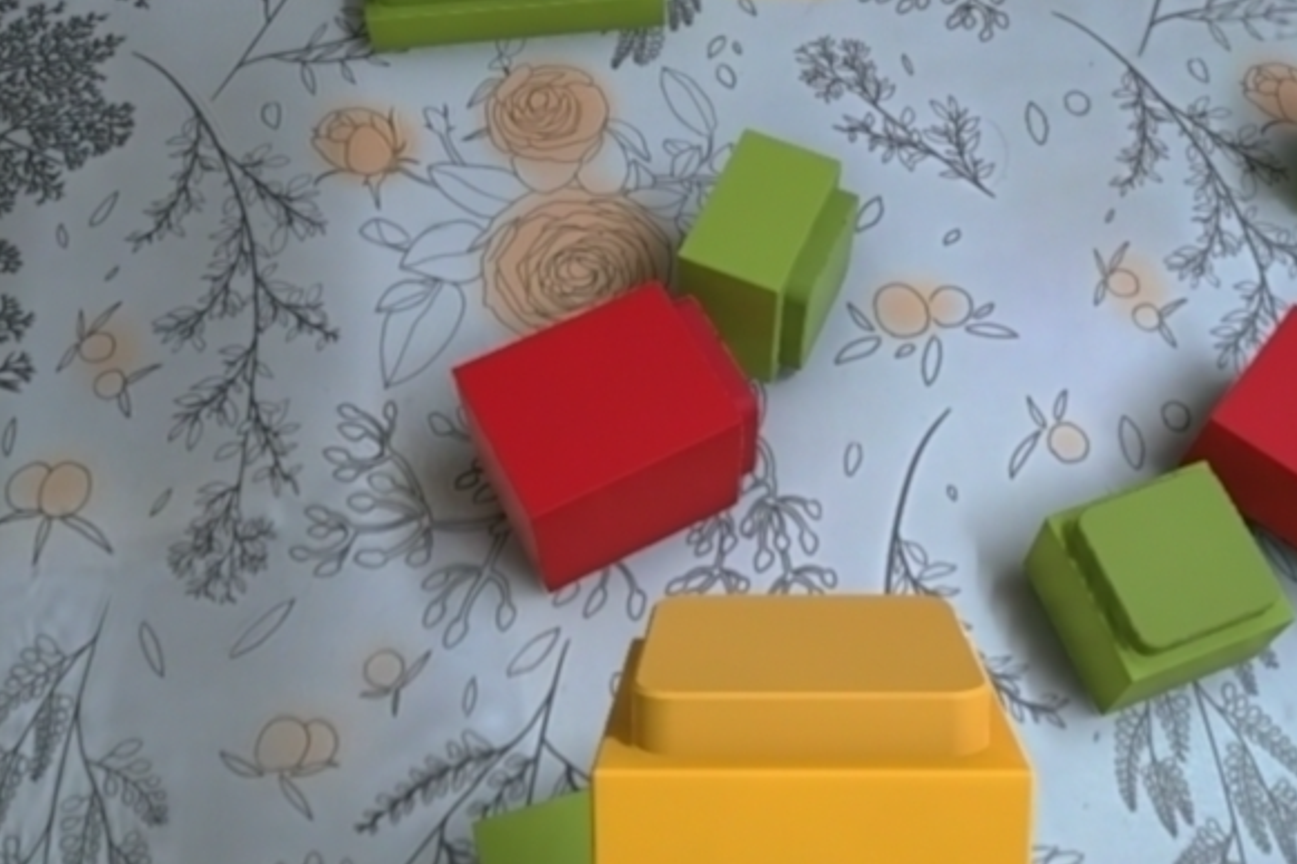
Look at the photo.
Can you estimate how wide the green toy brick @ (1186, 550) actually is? 3.7 cm
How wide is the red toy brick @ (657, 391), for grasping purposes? 4.8 cm
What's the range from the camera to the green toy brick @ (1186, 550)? 23.0 cm
